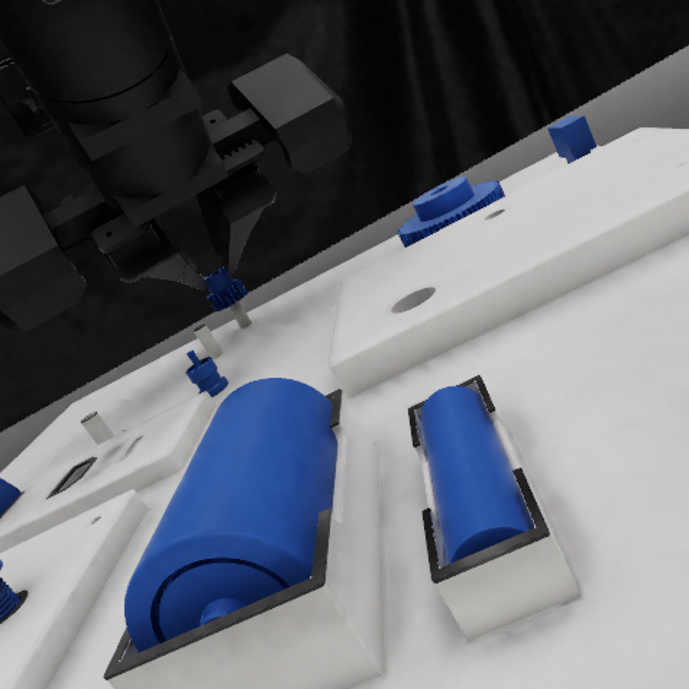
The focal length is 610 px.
Could you tell me how far apart the small blue gear at 222,280 and the blue bolt at 0,598 really are, in m? Round it. -> 0.22 meters
open gripper how much for the small blue gear at 222,280, in m? Round it. -> 0.02 meters
what is distance of the blue grooved cylinder at 212,378 to the camera
[m] Round it. -> 0.27 meters
The blue bolt at 0,598 and the small blue gear at 222,280: which of them is farther from the lens? -> the small blue gear
